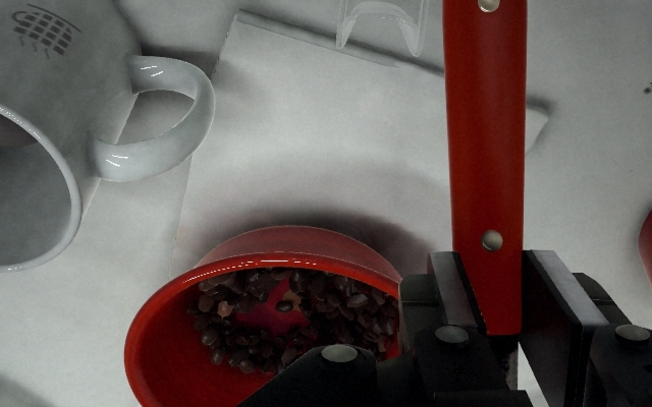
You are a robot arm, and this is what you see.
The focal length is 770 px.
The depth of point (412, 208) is 377mm.
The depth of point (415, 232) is 386mm.
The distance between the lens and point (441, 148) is 353mm.
